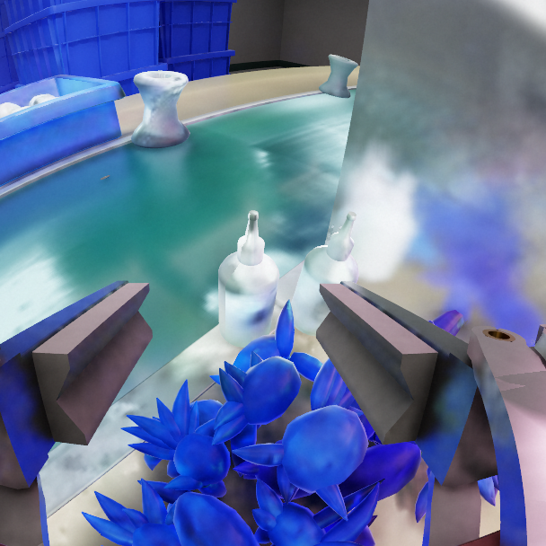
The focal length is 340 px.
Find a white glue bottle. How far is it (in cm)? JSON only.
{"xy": [238, 290], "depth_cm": 19.5}
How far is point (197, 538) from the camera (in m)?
0.112
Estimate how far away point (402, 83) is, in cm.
15.2
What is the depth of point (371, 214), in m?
0.222
